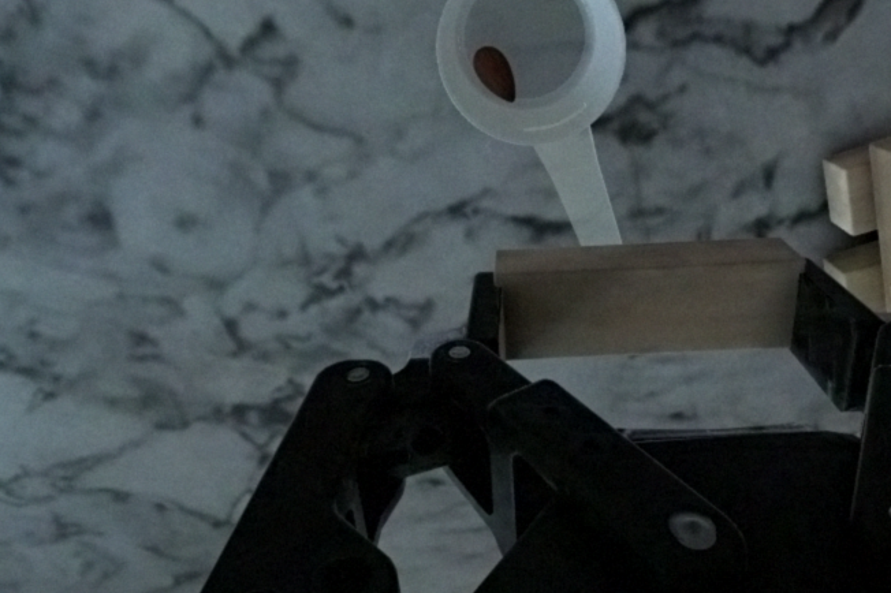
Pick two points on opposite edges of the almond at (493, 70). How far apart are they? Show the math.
Physical span ≈ 1.9 cm
Edge pixels: (482, 47), (509, 102)
Apparent span = √((509 - 482)² + (102 - 47)²) = 61 px
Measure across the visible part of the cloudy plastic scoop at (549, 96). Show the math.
Physical span ≈ 4.2 cm
Edge pixels: (448, 94), (613, 98)
Apparent span = √((613 - 448)² + (98 - 94)²) = 165 px
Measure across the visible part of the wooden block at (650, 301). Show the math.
Physical span ≈ 2.8 cm
Edge pixels: (648, 243), (653, 353)
Apparent span = √((653 - 648)² + (353 - 243)²) = 110 px
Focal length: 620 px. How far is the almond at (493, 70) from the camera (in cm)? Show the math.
Depth = focal length × physical span / apparent span = 620 × 1.9 / 61 = 19.3 cm
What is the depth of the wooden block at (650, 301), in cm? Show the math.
Depth = focal length × physical span / apparent span = 620 × 2.8 / 110 = 15.8 cm
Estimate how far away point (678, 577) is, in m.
0.067
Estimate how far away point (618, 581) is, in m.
0.072
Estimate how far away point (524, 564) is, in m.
0.075
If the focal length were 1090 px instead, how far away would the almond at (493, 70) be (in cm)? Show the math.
Depth = focal length × physical span / apparent span = 1090 × 1.9 / 61 = 34.0 cm
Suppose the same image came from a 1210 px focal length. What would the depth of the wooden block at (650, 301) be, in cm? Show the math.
Depth = focal length × physical span / apparent span = 1210 × 2.8 / 110 = 30.8 cm
